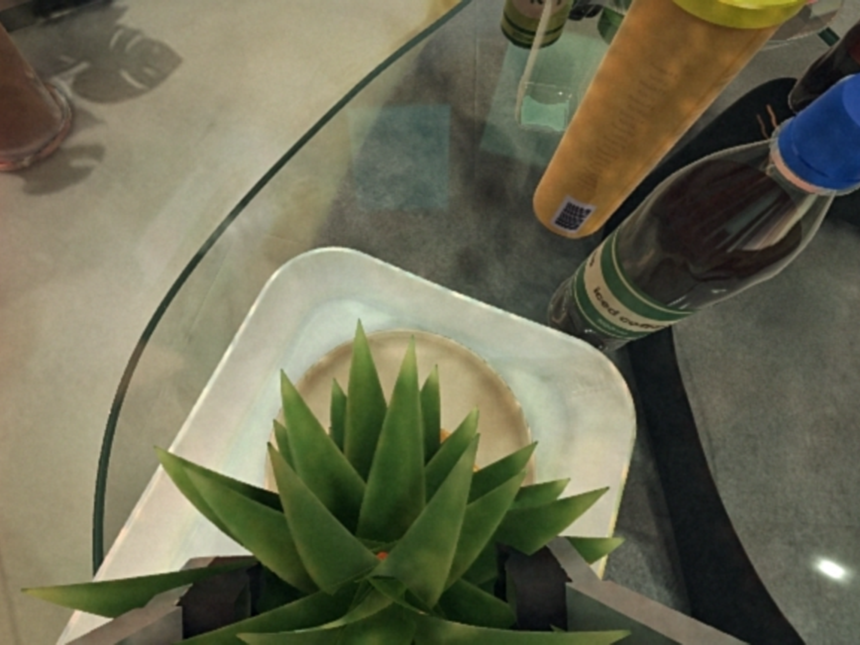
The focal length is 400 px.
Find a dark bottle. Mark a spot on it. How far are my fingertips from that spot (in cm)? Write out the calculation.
Where the fingertips would meet: at (383, 577), depth ~ 8.3 cm
Dark bottle: at (739, 193), depth ~ 15.1 cm
Ahead = object depth - fingertip depth = 15.1 - 8.3 = 6.8 cm
Right of the fingertips ~ 13.2 cm
Down from the fingertips ~ -10.3 cm
Straight-line distance = sqrt(ahead**2 + right**2 + down**2) = sqrt(6.8**2 + 13.2**2 + (-10.3)**2) = 18.1 cm
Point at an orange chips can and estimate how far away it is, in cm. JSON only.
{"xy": [605, 163], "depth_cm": 26.6}
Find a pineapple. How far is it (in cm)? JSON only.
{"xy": [417, 554], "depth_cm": 5.1}
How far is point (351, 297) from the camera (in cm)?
33.3
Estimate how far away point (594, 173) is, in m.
0.28
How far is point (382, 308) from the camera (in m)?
0.33
